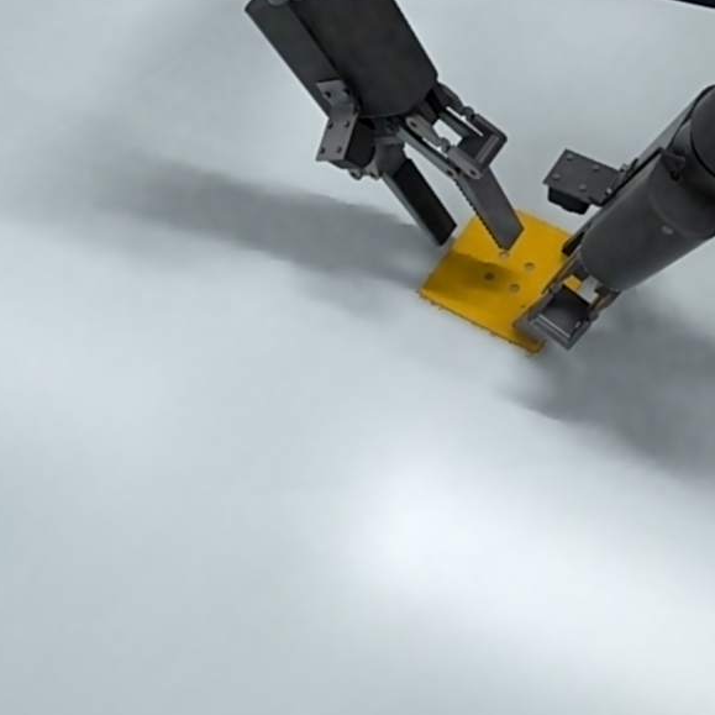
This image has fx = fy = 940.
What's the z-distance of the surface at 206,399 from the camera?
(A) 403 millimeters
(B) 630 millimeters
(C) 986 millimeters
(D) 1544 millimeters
B
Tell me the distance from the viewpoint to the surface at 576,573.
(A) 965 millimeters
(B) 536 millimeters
B
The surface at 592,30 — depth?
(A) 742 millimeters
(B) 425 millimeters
A
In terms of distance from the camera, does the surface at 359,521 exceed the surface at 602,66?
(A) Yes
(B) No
B
